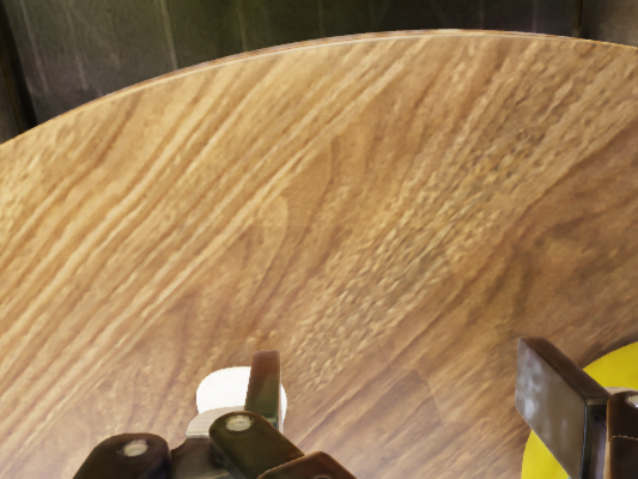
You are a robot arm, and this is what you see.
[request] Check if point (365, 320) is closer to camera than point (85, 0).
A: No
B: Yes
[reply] B
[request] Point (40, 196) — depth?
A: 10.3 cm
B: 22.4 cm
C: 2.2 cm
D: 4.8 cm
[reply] B
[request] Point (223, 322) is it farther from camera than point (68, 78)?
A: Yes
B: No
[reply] B
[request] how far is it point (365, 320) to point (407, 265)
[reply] 3.0 cm.
